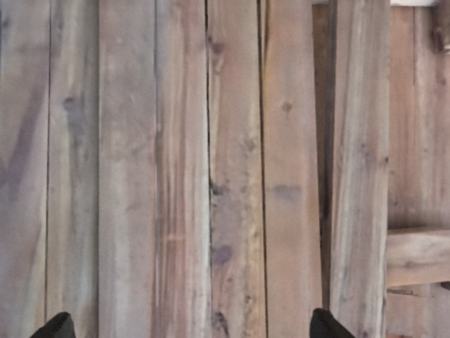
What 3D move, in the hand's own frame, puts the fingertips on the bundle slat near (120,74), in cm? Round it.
8 left / 6 up / 23 forward
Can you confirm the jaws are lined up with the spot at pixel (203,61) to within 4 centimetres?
No
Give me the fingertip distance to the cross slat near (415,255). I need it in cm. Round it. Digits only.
31
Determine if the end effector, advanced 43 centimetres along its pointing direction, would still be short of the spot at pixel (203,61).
No
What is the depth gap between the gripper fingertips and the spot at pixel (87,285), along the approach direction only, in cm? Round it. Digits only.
13
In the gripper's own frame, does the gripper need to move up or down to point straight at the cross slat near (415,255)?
down
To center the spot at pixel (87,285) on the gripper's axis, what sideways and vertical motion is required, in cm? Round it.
11 left / 13 down
